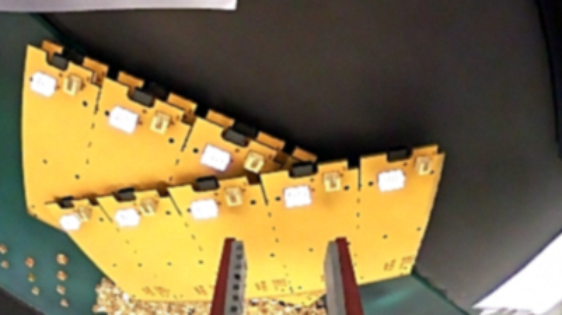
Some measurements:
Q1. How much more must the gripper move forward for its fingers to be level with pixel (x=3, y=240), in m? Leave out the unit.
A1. 0.022

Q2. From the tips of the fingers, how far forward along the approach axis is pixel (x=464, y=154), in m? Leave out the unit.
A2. 0.052

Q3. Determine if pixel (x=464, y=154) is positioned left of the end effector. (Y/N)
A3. N

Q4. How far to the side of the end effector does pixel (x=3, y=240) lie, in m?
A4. 0.245 to the left

